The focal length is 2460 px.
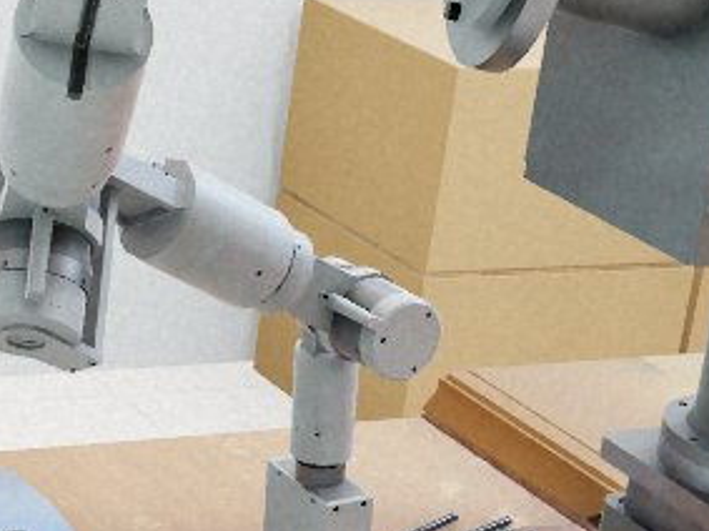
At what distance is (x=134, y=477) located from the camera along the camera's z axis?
93.29 inches

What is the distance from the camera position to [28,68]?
1.286 meters

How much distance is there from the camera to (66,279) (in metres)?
1.478

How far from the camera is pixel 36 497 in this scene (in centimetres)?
227.0

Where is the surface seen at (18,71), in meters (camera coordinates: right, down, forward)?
(-0.176, -0.102, 1.300)

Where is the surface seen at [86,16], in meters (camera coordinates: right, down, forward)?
(-0.138, -0.128, 1.274)

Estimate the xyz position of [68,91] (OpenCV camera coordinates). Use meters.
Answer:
(-0.150, -0.091, 1.299)

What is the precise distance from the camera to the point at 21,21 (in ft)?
4.233

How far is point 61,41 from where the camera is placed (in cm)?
128.9

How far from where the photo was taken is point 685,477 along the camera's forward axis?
144.0cm

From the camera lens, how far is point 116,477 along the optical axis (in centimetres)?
236.3

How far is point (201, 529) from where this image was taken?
227.2 centimetres
